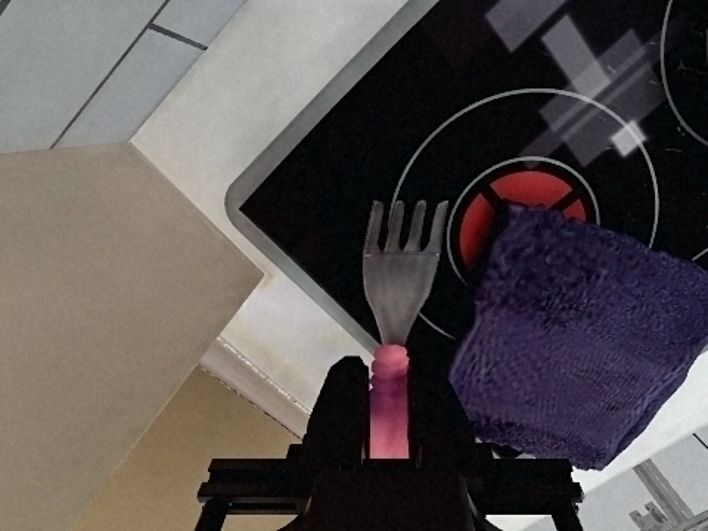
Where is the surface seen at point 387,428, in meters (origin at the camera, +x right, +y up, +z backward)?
(0.013, -0.059, -0.136)

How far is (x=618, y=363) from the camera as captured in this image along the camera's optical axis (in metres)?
0.151

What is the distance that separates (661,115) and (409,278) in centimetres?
11.0

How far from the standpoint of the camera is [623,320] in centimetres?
14.3

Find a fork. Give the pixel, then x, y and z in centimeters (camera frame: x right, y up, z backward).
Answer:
[391,288], at (1.3, -0.8, -12.7)

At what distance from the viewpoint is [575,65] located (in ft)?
0.412

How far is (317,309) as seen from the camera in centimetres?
17.1

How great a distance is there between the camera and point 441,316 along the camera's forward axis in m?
0.164

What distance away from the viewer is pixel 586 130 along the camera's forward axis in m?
0.132

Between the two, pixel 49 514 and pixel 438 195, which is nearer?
pixel 49 514

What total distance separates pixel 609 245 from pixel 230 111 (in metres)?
0.149

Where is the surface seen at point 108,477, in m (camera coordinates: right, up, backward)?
(-0.046, -0.040, -0.076)

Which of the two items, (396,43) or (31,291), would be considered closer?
(31,291)

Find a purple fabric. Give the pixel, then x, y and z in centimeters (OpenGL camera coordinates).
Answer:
(550, 280), at (7.6, -0.6, -14.0)

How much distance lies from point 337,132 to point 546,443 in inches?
6.46

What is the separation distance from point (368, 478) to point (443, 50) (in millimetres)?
129

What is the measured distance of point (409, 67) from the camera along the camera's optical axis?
0.428 feet

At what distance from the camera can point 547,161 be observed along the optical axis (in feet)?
0.450

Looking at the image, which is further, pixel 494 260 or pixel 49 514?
pixel 494 260
